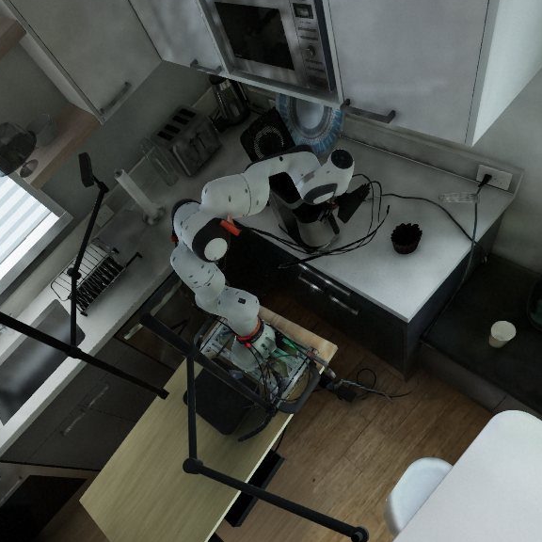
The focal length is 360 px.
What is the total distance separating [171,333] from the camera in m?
0.80

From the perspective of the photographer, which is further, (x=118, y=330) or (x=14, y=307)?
(x=14, y=307)

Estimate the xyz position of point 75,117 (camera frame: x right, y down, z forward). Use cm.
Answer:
(-90.7, -65.2, 184.8)

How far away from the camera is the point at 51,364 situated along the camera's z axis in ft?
6.87

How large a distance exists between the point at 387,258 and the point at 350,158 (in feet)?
1.61

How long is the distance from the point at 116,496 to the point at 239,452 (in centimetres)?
60.1

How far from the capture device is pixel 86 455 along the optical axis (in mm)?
2005

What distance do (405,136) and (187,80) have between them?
52.43 inches

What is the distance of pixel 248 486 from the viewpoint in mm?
616

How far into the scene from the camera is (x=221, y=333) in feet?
5.43

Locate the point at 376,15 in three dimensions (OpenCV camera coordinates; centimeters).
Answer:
(23.7, -54.8, 97.1)

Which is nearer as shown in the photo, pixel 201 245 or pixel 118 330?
pixel 201 245

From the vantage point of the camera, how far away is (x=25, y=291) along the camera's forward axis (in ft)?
6.80

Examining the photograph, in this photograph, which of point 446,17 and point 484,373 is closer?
point 446,17

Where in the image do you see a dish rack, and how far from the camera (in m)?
(101, 283), 1.946 m

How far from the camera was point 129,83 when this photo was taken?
1.81 metres

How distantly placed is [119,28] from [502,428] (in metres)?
2.15

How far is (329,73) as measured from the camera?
1234 millimetres
